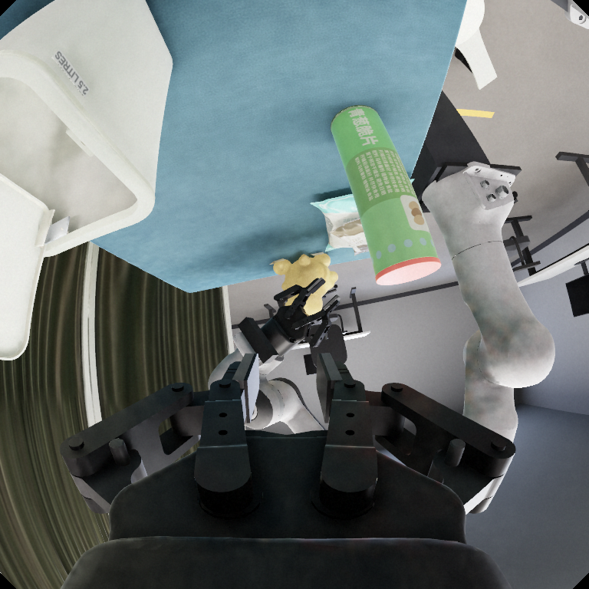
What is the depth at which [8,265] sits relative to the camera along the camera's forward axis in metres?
0.12

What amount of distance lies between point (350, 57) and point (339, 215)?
0.931ft

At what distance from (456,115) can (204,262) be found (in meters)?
0.68

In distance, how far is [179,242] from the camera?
1.750 ft

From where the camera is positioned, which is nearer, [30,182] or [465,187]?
[30,182]

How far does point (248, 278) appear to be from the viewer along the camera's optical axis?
2.732ft

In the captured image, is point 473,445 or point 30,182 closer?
point 473,445

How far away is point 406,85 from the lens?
241 millimetres

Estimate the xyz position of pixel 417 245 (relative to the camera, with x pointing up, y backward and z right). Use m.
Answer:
(0.043, -0.226, 0.108)

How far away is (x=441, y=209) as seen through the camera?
1.477ft

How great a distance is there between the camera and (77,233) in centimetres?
15.2

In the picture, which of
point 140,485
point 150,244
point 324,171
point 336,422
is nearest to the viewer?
point 140,485

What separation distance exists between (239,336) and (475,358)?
0.43 meters

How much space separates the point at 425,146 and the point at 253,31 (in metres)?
0.38

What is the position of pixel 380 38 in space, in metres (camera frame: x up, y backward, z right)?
(0.249, -0.181, 0.083)

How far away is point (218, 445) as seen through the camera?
6.1cm

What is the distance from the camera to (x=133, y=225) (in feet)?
1.42
